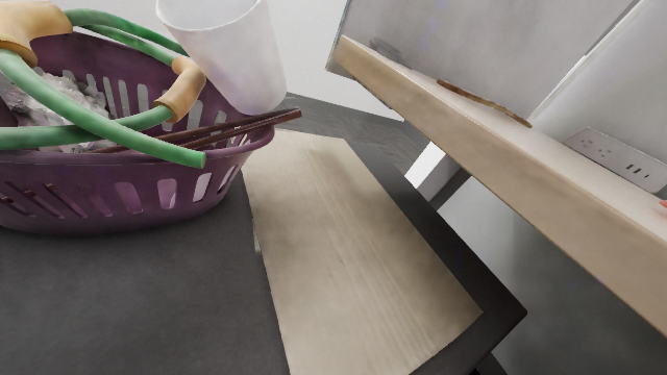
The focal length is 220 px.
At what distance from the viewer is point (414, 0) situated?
282 mm

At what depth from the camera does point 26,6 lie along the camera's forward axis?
0.404 ft

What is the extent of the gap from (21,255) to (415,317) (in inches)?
11.64

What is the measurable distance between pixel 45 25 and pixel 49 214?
4.40 inches

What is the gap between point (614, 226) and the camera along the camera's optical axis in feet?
0.316

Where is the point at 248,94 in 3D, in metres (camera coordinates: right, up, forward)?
(-0.072, 0.080, 0.187)

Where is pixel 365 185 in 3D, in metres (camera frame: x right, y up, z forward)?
(0.052, 0.003, 0.356)

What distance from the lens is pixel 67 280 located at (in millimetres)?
136

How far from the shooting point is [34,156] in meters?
0.090

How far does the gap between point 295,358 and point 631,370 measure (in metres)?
0.933

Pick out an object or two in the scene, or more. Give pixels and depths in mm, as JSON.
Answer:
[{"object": "flat rectangular panel", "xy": [373, 322], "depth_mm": 192}, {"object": "chopstick", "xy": [202, 131], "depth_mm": 188}, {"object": "thin brown strip", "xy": [529, 125], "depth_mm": 415}, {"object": "white power strip", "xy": [628, 164], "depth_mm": 492}]

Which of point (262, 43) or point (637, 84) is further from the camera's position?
point (637, 84)

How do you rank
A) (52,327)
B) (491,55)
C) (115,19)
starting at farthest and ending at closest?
(491,55) > (115,19) > (52,327)

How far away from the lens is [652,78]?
1.712 feet

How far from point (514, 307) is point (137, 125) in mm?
425

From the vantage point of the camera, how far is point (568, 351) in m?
0.639

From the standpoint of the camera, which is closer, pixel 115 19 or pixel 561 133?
pixel 115 19

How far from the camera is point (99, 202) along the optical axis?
17.4 cm
